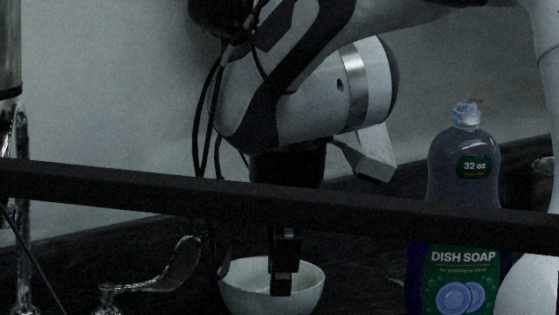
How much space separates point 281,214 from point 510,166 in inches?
59.12

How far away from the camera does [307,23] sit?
1.784 metres

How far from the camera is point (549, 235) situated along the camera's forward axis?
1.092 metres

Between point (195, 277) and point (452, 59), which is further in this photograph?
point (452, 59)

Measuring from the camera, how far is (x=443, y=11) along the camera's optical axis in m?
1.757

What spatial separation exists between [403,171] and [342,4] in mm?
759

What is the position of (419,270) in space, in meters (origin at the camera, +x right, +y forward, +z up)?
(0.145, 2.167, -0.117)

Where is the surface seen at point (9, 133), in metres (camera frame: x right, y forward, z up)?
(-0.252, 1.950, 0.022)

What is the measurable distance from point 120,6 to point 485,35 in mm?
541

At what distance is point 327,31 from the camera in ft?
5.805

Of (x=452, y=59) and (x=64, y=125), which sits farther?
(x=452, y=59)

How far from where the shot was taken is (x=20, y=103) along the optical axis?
200.4 cm

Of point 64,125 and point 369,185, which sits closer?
point 64,125

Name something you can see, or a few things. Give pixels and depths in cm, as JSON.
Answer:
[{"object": "faucet handle", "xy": [186, 258], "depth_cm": 220.0}]

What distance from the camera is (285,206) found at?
1126 mm

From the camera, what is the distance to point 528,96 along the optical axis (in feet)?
8.581

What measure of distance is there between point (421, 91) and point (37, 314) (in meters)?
0.612

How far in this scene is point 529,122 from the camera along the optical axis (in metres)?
2.628
